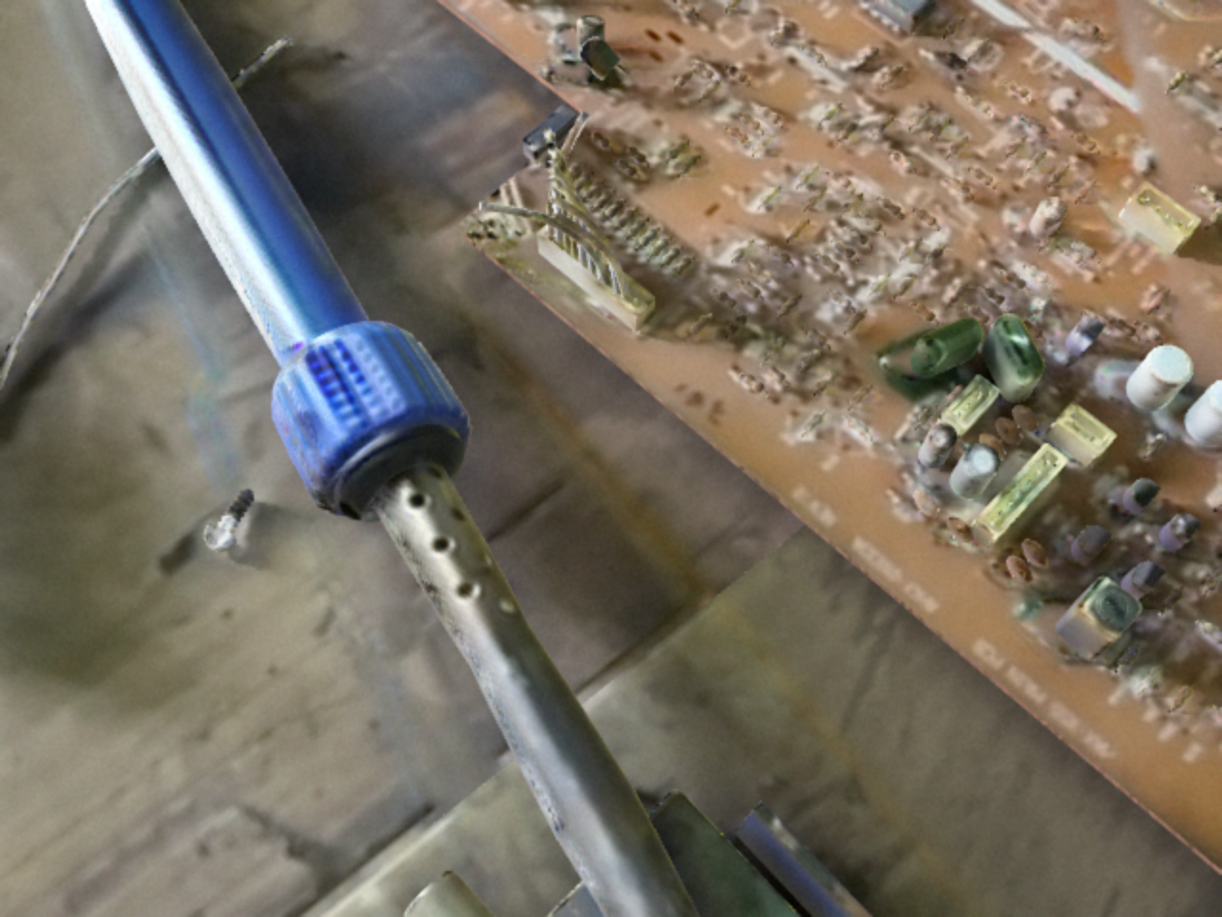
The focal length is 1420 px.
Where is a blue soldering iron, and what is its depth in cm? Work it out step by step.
Location: (335, 425)
Edge pixels: (313, 500), (469, 416)
Apparent size = √((469 - 313)² + (500 - 416)²) = 177 px
True size ≈ 2.5 cm
Depth = focal length · true size / apparent size = 1420 · 2.5 / 177 = 20.1 cm
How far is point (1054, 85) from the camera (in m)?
0.244
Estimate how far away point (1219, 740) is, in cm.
20.1
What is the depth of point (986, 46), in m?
0.246
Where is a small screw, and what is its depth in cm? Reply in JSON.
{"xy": [218, 541], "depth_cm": 21.4}
